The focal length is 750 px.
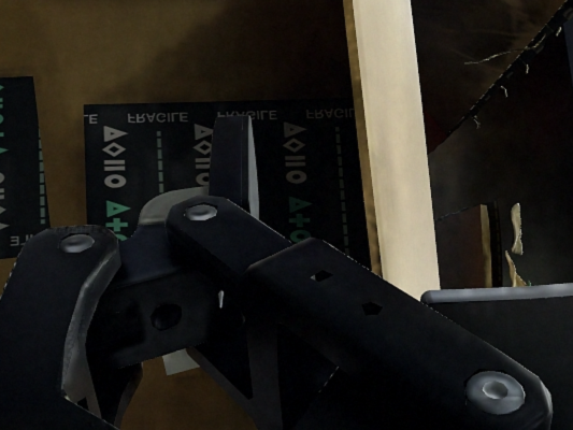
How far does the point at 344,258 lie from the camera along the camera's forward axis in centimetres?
9.7

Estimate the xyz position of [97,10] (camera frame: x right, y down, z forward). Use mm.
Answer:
(-70, -76, 280)

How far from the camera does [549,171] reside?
42.8 cm

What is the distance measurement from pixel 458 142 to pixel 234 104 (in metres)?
0.384

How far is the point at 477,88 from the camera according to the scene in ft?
1.285

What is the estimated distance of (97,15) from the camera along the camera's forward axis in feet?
0.919

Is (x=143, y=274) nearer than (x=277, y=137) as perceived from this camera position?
Yes

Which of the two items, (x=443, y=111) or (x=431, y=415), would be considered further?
(x=443, y=111)

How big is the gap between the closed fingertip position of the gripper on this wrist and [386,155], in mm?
20

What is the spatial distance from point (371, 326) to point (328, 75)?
0.667 ft

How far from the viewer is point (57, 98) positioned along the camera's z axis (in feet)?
0.905

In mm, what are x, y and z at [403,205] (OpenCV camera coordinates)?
(32, -3, 207)

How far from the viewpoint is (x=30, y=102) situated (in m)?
0.275

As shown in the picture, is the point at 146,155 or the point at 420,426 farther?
the point at 146,155

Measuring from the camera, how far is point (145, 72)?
278 millimetres

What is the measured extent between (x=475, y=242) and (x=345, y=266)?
0.195 m

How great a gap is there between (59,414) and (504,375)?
0.157 ft

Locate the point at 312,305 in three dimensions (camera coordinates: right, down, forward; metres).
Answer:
(0.003, 0.011, 0.089)

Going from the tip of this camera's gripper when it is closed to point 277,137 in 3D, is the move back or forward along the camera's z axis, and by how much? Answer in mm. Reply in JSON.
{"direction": "forward", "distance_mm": 104}

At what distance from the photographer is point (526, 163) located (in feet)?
1.529

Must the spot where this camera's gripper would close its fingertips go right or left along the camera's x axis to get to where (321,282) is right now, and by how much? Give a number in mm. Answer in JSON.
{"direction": "left", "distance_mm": 27}

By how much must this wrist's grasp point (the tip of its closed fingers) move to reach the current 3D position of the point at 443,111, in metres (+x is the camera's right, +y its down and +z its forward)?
(0.061, -0.041, 0.272)

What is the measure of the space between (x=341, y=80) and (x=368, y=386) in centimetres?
20.7

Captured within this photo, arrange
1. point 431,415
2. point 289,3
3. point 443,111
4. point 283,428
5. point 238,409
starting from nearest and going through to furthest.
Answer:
point 431,415
point 283,428
point 238,409
point 289,3
point 443,111

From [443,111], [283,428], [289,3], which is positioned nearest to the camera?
[283,428]

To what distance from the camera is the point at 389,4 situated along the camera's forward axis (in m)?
0.221

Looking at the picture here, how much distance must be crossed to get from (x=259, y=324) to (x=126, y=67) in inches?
7.82
